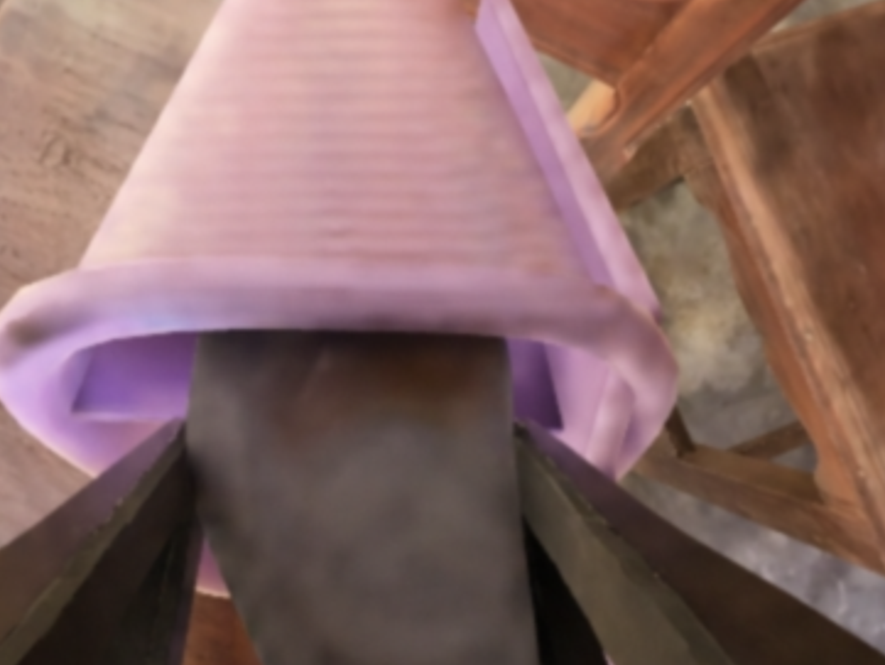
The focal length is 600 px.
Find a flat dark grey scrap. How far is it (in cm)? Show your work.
Location: (351, 467)
Edge pixels: (203, 528), (519, 498)
Span in the image = √((519 − 203)² + (528 − 498)²) = 317 px
Actual span ≈ 4.3 cm
Depth = focal length × actual span / span in the image = 600 × 4.3 / 317 = 8.1 cm
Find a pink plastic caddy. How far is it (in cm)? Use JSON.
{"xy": [251, 207], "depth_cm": 10.0}
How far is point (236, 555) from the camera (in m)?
0.077
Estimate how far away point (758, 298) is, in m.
0.484
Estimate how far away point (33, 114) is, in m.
0.398
